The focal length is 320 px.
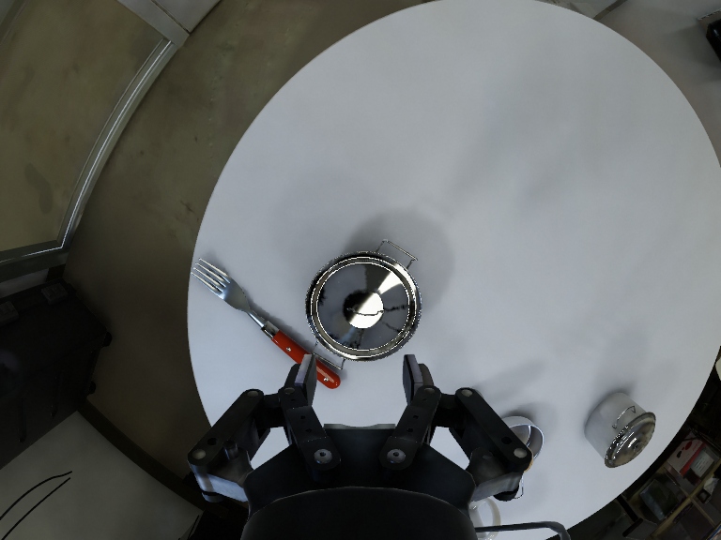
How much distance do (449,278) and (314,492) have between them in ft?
0.879

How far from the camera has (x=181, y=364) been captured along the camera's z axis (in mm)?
1144

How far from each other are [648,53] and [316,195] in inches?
52.96

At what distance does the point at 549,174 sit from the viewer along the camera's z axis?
29.0 cm

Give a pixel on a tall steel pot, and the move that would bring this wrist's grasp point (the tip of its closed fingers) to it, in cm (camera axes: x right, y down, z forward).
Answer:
(612, 413), offset (34.1, 13.4, 11.1)

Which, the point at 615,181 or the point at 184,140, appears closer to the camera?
the point at 615,181

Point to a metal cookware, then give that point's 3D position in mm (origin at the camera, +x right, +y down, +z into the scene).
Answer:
(346,292), at (-12, 19, 274)

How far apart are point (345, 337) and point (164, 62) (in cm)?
127.5

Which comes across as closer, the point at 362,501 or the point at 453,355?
the point at 362,501

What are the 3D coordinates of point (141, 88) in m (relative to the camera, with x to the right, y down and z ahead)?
(-0.825, -0.684, 0.889)

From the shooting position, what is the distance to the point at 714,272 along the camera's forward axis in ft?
1.015

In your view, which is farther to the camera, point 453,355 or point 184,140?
point 184,140

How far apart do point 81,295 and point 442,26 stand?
5.382ft

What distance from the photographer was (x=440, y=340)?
1.069ft

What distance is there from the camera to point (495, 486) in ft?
0.321

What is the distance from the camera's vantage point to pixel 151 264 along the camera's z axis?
1.063 meters

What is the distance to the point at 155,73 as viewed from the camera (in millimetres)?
896

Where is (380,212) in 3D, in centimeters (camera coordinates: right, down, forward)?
(1.9, -5.4, 30.0)

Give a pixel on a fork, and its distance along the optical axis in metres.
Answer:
[279,337], 0.313 metres

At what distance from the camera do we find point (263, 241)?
0.306 metres
